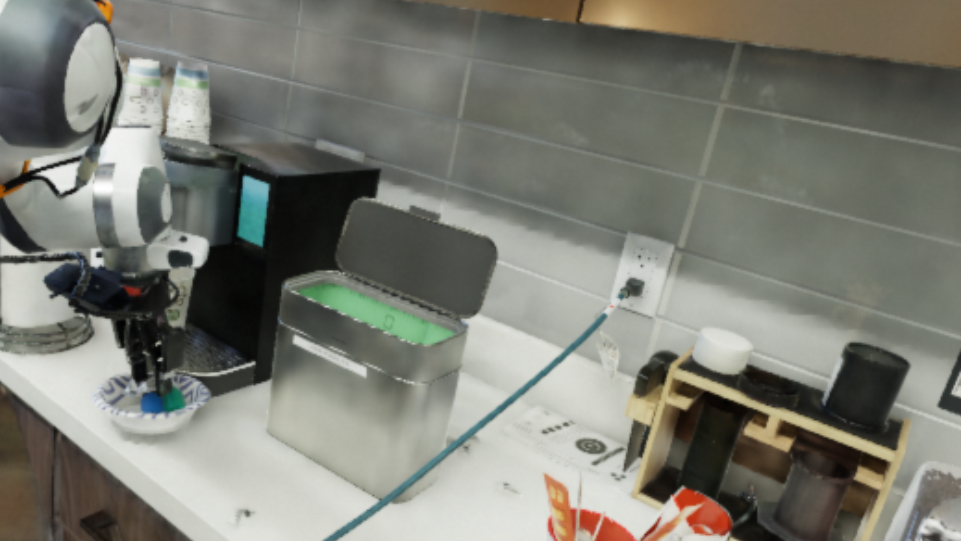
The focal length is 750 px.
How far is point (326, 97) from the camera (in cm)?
145.0
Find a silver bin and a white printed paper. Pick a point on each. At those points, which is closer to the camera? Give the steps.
Silver bin: pixel (343, 358), depth: about 92.2 cm
White printed paper: pixel (536, 434), depth: about 113.4 cm
Depths: 92.2 < 113.4
Answer: silver bin
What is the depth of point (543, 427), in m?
1.16
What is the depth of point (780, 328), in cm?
100.3
